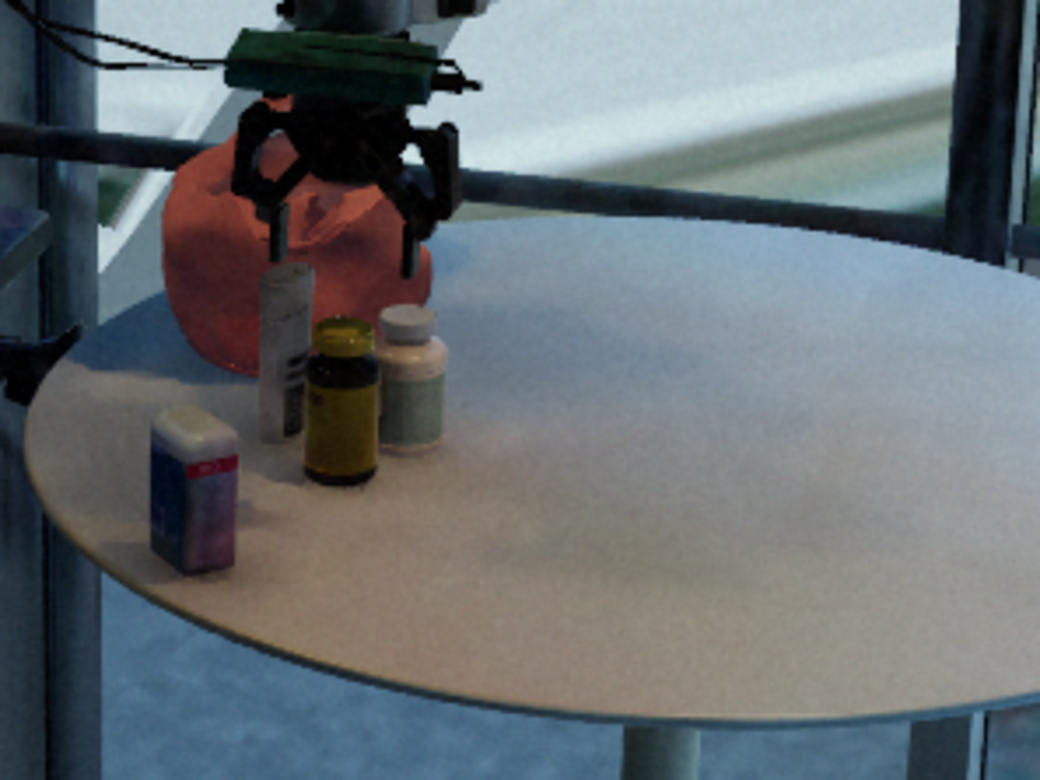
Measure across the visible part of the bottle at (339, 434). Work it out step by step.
True span ≈ 8.8 cm
Edges: (338, 485), (343, 357)
Span in the image = √((343 − 338)² + (485 − 357)²) = 128 px
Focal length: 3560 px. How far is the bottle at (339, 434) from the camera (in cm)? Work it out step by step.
Depth = focal length × true span ÷ span in the image = 3560 × 8.8 ÷ 128 = 244.8 cm
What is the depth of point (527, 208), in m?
3.41
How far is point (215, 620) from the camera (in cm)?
216.8
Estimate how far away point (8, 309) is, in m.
3.57
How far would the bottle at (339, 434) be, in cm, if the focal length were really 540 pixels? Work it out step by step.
Depth = focal length × true span ÷ span in the image = 540 × 8.8 ÷ 128 = 37.1 cm
